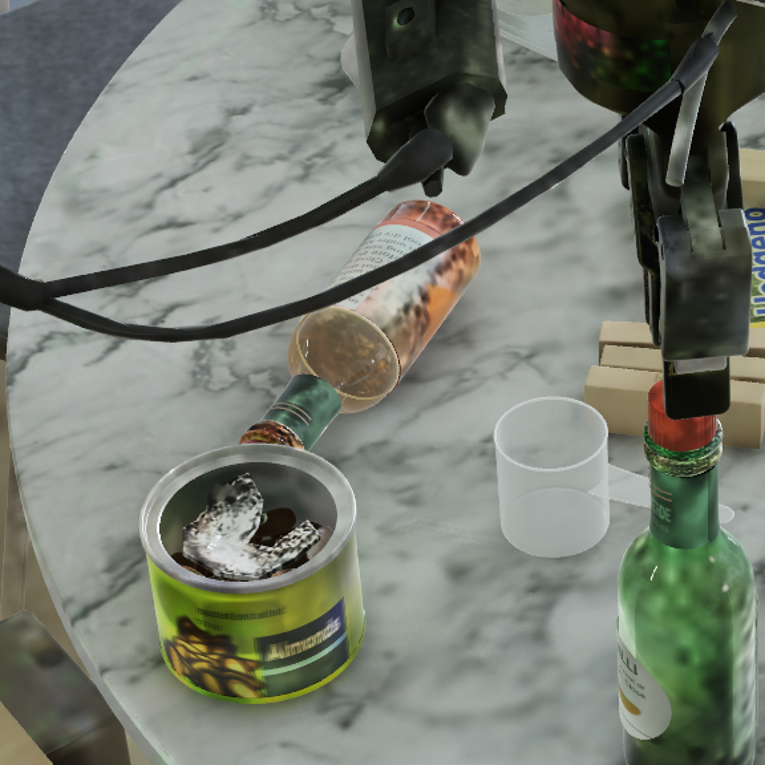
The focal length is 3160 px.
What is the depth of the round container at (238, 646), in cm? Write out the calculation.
True span ≈ 10.5 cm
Opposite edges: (241, 444), (262, 703)
Span in pixels = √((262 − 241)² + (703 − 444)²) = 260 px
Distance from the camera = focal length × true span ÷ span in pixels = 3160 × 10.5 ÷ 260 = 127.6 cm
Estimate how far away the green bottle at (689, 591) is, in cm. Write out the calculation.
True span ≈ 5.0 cm
Opposite edges: (617, 591), (757, 591)
Span in pixels = 757 − 617 = 140 px
Distance from the camera = focal length × true span ÷ span in pixels = 3160 × 5.0 ÷ 140 = 112.9 cm
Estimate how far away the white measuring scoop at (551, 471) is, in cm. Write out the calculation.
True span ≈ 6.5 cm
Opposite edges: (510, 409), (598, 541)
Span in pixels = √((598 − 510)² + (541 − 409)²) = 159 px
Distance from the camera = focal length × true span ÷ span in pixels = 3160 × 6.5 ÷ 159 = 129.2 cm
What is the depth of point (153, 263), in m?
0.904
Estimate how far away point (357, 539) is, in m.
1.308
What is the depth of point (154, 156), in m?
1.534
